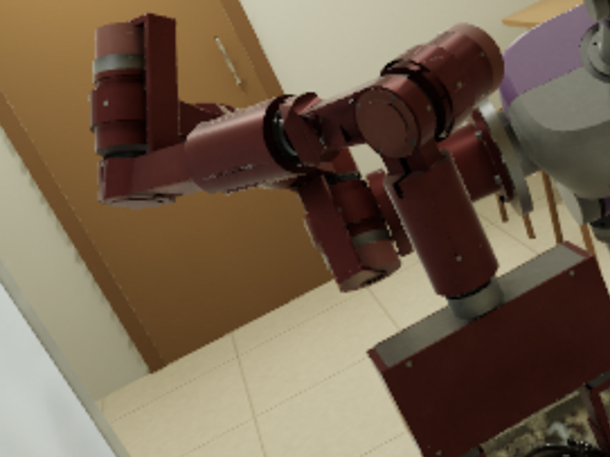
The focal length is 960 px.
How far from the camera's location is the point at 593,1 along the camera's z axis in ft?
3.163

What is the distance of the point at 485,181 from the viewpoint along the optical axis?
1150 mm

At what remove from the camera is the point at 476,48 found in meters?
0.614

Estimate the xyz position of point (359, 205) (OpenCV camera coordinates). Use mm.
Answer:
(68, -27, 1163)

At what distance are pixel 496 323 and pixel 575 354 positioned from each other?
0.064m

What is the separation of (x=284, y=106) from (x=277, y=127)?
1.8cm

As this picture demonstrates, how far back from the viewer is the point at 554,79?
1.083 meters

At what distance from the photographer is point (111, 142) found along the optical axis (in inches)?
34.01

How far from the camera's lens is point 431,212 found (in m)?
0.588

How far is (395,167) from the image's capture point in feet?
1.981

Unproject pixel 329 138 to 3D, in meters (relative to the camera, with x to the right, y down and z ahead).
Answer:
(0.019, -0.064, 0.685)

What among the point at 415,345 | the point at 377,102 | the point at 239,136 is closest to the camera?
the point at 377,102

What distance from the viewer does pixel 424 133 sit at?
577 mm

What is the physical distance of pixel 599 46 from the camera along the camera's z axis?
42.51 inches

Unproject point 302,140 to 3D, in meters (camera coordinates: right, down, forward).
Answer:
(0.000, -0.062, 0.692)

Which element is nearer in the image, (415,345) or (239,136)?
(415,345)

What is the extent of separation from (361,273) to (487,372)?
0.515 m

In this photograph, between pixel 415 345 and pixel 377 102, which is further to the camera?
pixel 415 345

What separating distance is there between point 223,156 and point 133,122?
15.7 cm

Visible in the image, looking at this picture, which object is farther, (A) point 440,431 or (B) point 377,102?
(A) point 440,431

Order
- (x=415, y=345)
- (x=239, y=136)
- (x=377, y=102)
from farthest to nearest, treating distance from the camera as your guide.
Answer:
(x=239, y=136), (x=415, y=345), (x=377, y=102)

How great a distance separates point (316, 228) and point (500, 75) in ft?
1.790

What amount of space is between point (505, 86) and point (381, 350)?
22.04 inches
